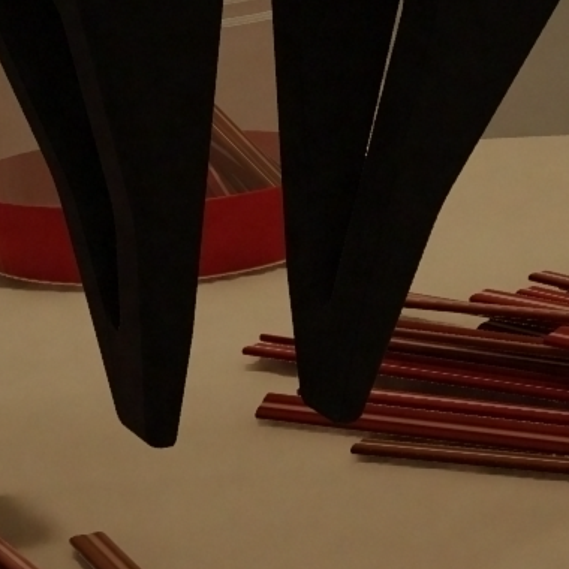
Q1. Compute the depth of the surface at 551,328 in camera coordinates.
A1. Maybe 556 millimeters.

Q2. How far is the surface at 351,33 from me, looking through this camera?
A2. About 385 millimeters from the camera.

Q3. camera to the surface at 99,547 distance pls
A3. 452 millimeters, roughly.

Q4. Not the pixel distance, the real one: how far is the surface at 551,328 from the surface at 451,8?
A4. Just about 221 millimeters.

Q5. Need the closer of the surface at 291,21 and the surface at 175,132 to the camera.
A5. It looks like the surface at 175,132 is nearer.

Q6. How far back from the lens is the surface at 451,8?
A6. About 341 millimeters from the camera.

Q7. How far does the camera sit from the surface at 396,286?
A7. I'd say 361 millimeters.

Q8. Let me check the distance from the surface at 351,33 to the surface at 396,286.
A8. Looks like 42 millimeters.

